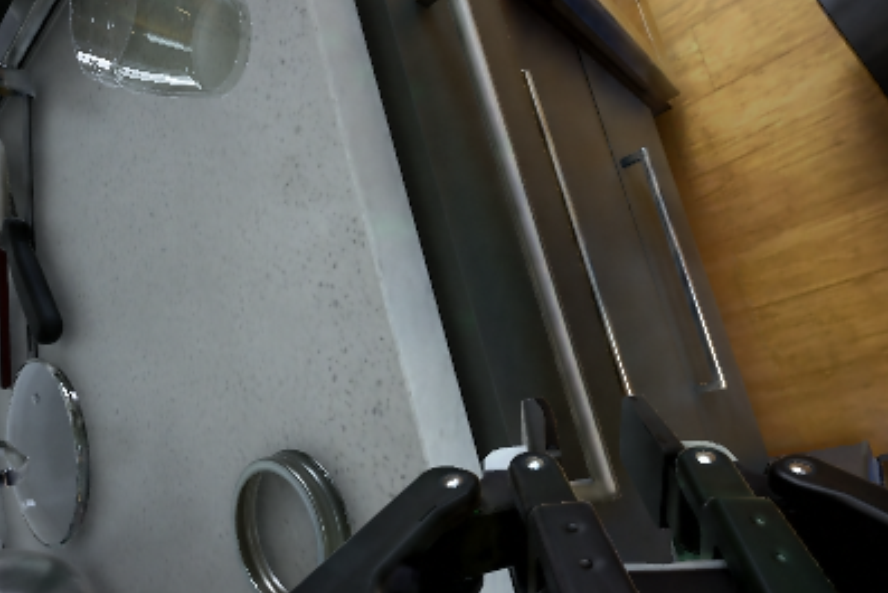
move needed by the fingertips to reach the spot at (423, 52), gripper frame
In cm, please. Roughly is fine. left: 6, up: 15 and forward: 21
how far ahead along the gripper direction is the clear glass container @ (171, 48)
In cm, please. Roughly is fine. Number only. 16
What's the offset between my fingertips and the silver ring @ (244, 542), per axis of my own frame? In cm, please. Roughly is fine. left: 17, down: 14 and forward: 13
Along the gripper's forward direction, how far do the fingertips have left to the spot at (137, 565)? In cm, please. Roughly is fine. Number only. 22
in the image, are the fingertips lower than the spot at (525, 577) no
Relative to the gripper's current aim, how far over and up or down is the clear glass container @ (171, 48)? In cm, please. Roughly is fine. left: 19 and up: 14
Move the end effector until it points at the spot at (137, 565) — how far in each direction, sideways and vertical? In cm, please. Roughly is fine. left: 30 and down: 22
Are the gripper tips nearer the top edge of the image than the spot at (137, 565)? yes
